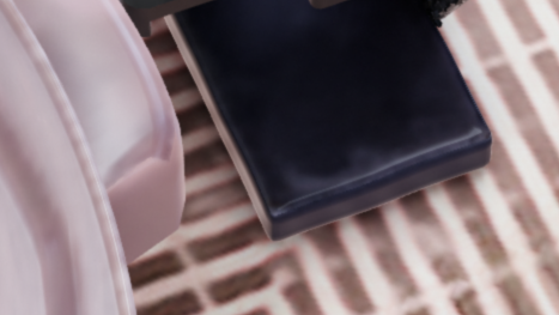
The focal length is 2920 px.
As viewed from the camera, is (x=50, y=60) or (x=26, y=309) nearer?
(x=50, y=60)

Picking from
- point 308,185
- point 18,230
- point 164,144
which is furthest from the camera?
point 308,185

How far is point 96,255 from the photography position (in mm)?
437

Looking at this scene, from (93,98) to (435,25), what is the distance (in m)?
0.359

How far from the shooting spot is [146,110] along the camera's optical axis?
443mm

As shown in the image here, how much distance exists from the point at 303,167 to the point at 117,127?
33.0 cm

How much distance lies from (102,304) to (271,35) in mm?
356

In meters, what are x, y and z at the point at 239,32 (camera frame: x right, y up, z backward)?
(-0.011, 0.034, -0.792)

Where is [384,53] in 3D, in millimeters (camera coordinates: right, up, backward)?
(28, 28, -788)

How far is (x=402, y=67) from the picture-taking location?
0.786m

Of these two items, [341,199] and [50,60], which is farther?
[341,199]

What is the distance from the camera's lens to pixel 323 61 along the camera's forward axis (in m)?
0.787

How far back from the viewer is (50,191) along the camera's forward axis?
0.461m

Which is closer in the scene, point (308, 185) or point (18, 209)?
point (18, 209)

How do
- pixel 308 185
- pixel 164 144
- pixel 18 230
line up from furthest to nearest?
pixel 308 185, pixel 18 230, pixel 164 144

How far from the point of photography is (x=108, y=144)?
439 millimetres

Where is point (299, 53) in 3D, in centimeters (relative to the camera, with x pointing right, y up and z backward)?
(0.5, 2.8, -78.8)

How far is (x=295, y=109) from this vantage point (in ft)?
2.556

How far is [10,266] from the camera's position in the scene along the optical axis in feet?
1.602

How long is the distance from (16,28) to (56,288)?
46mm

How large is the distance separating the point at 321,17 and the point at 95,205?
369 millimetres

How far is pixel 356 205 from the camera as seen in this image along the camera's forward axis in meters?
0.774

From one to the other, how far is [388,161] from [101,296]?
1.101 ft
